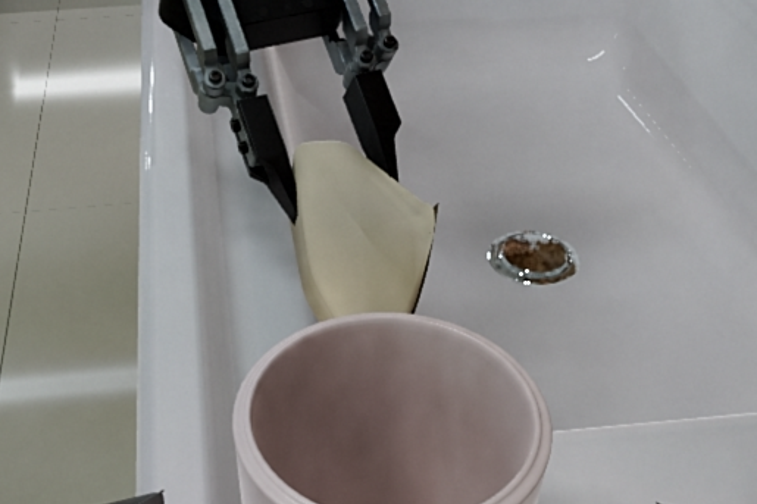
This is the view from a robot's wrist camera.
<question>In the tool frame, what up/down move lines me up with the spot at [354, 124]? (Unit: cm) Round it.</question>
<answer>Up by 9 cm</answer>
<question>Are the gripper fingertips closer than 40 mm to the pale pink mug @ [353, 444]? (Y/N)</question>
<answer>N</answer>
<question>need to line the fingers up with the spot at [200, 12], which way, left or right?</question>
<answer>Left</answer>
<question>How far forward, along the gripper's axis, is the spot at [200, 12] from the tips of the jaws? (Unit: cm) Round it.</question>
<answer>20 cm</answer>
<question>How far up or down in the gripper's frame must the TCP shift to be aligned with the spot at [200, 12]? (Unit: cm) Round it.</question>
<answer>Up by 14 cm</answer>
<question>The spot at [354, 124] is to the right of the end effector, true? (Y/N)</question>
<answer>N</answer>
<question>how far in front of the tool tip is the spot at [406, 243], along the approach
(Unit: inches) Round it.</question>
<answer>7 in</answer>
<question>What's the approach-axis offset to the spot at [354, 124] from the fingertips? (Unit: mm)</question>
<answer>229 mm</answer>
